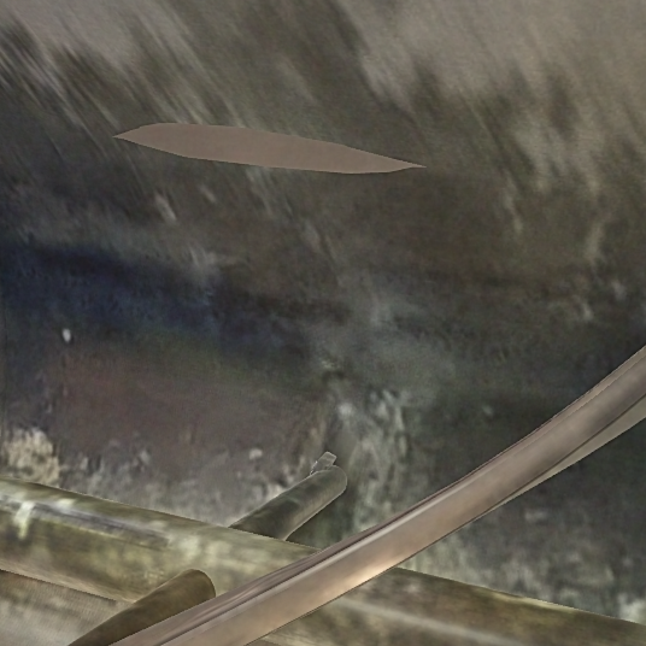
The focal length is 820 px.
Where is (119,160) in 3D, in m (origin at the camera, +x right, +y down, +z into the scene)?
(-0.100, -0.079, 0.408)

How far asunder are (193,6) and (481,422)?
249mm

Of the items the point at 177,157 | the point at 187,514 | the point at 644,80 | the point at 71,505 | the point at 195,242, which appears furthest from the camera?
the point at 187,514

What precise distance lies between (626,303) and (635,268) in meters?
0.02

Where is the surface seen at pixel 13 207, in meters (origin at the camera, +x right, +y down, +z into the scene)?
(-0.172, -0.064, 0.465)

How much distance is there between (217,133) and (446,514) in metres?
0.28

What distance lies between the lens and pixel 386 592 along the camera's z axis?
0.26m

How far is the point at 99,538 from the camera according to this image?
0.28 metres

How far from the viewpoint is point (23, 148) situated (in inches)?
16.62

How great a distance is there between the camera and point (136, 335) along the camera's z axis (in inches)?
19.13

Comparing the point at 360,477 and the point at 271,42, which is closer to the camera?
the point at 271,42

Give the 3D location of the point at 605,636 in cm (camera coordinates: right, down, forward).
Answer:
(8.4, 9.3, 23.9)

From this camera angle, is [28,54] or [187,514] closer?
[28,54]

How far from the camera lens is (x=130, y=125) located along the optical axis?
15.00 inches

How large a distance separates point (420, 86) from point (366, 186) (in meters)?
0.08

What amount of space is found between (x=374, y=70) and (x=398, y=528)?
216 mm

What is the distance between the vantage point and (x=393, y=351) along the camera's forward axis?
0.43m

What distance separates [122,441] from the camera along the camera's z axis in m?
0.50

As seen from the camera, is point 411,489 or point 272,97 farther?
point 411,489

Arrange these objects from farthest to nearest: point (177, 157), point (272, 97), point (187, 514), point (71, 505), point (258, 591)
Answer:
point (187, 514), point (177, 157), point (272, 97), point (71, 505), point (258, 591)

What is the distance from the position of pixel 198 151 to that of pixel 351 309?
112mm

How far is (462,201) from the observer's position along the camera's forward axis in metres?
0.36

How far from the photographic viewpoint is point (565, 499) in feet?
1.38
